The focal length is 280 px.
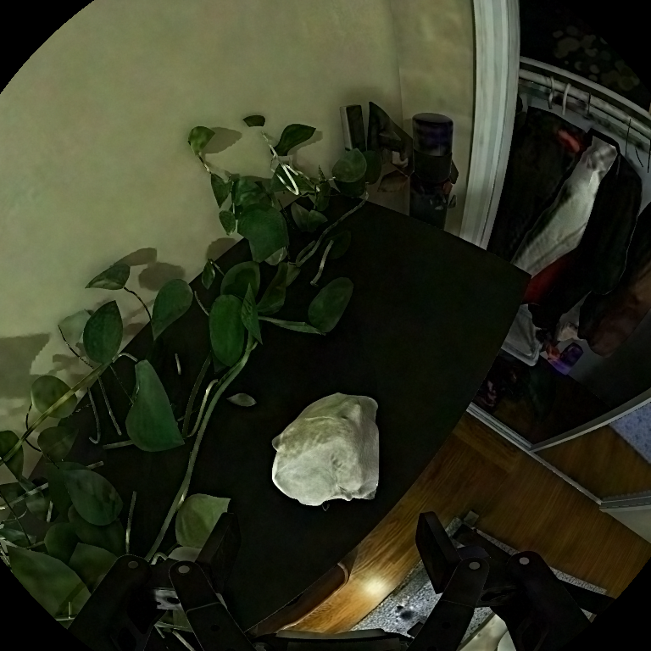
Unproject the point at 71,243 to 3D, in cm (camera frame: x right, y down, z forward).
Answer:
(-30.9, -10.0, 22.3)

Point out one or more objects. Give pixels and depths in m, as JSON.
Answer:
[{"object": "purple cylinder", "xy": [425, 132], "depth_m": 0.392}]

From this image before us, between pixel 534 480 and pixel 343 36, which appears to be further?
pixel 534 480

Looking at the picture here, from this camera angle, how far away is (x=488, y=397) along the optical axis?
1.436m

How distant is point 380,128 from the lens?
0.459 metres

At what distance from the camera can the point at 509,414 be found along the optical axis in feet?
4.714

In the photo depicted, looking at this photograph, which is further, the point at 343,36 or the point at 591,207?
the point at 591,207

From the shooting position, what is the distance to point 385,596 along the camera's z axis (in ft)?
3.269

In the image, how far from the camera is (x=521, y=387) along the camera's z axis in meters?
1.428

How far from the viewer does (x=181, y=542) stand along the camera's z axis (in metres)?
0.173

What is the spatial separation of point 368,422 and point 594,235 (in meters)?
0.927

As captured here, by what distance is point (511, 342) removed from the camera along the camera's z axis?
4.364 feet

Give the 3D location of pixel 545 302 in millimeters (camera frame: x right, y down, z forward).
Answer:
(877, -93, 850)

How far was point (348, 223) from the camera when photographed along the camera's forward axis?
0.383m

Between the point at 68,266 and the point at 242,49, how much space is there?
0.368 m

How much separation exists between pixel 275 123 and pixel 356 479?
0.469 meters

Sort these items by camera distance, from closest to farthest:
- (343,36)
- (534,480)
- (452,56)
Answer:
(343,36)
(452,56)
(534,480)

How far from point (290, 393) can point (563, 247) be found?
2.907 feet
